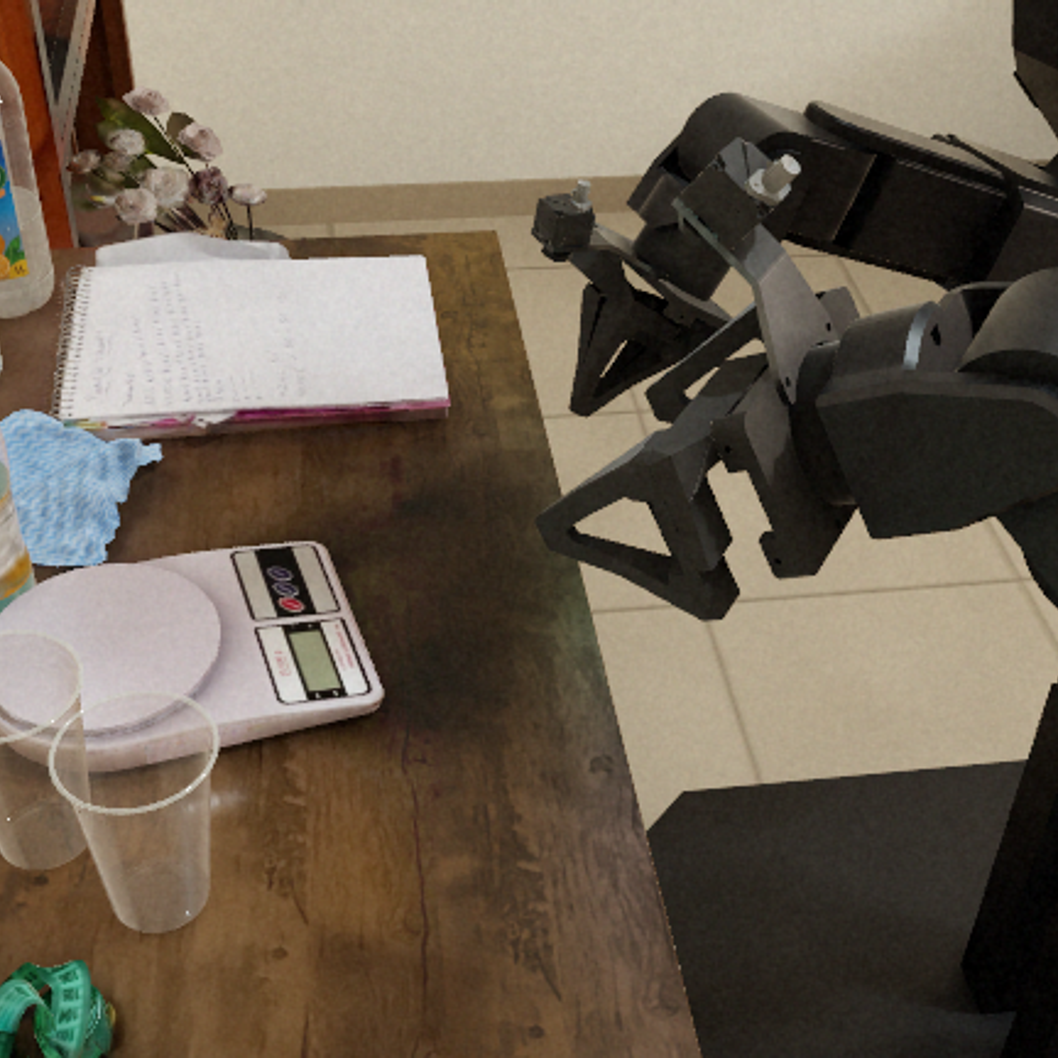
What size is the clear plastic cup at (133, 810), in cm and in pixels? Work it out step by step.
Actual span ~ 12.4 cm
Endpoints: (133, 690), (133, 928)
Apparent span = 928 - 690 = 238 px
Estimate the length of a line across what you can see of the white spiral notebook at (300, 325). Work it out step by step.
Actual span ~ 28.3 cm
Endpoints: (59, 342), (435, 316)
Apparent span = sqrt((435 - 59)**2 + (342 - 316)**2) = 377 px
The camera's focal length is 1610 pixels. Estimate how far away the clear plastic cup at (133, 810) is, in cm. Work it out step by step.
Depth = focal length * actual span / apparent span = 1610 * 12.4 / 238 = 83.9 cm
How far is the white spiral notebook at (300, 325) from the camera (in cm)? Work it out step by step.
Depth = focal length * actual span / apparent span = 1610 * 28.3 / 377 = 120.9 cm
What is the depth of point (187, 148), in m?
1.677
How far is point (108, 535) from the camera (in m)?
1.056
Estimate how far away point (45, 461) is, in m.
1.116
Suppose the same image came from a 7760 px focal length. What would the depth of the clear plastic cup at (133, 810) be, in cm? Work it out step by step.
Depth = focal length * actual span / apparent span = 7760 * 12.4 / 238 = 404.3 cm
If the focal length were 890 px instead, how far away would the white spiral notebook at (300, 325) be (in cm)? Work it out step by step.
Depth = focal length * actual span / apparent span = 890 * 28.3 / 377 = 66.8 cm
